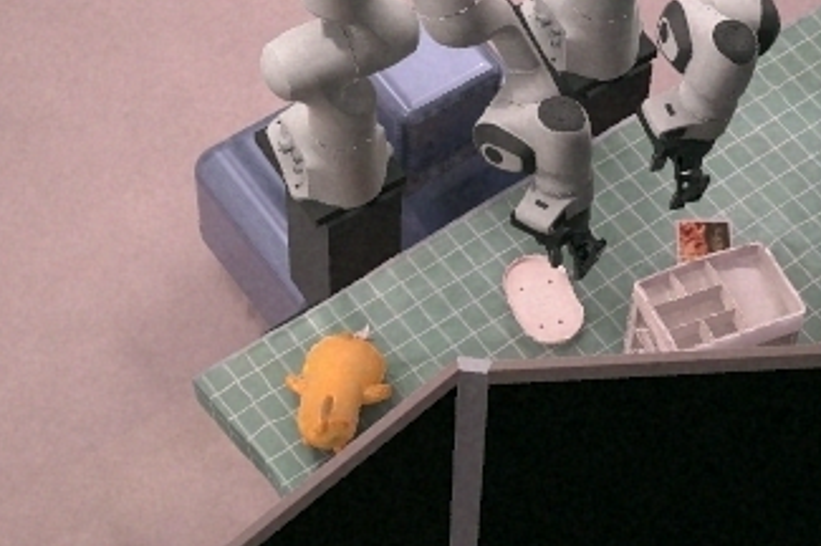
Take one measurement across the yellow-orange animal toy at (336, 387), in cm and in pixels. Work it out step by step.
Real size ≈ 17.1 cm
Endpoints: (300, 429), (373, 347)
Apparent size = √((373 − 300)² + (429 − 347)²) = 110 px
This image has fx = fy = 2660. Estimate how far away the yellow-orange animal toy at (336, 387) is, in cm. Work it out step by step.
Depth = focal length × real size / apparent size = 2660 × 17.1 / 110 = 413.5 cm
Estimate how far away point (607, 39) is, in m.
4.39
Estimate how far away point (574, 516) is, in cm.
329.0
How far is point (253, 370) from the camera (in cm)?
414.9
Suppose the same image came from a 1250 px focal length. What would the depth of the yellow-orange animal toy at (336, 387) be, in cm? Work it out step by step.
Depth = focal length × real size / apparent size = 1250 × 17.1 / 110 = 194.3 cm
